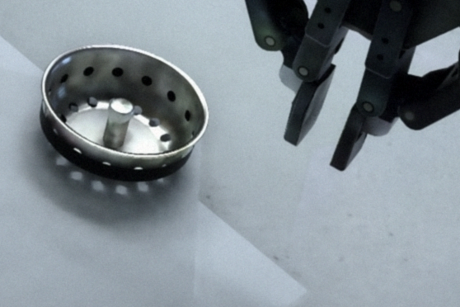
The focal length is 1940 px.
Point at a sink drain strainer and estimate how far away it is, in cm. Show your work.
Location: (107, 73)
Endpoints: (41, 90), (201, 136)
Apparent size = √((201 − 41)² + (136 − 90)²) = 166 px
Physical size ≈ 7.8 cm
Depth = focal length × physical size / apparent size = 1940 × 7.8 / 166 = 91.2 cm
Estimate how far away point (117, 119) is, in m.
0.925
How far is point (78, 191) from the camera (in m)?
0.911
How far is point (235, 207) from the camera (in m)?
0.938
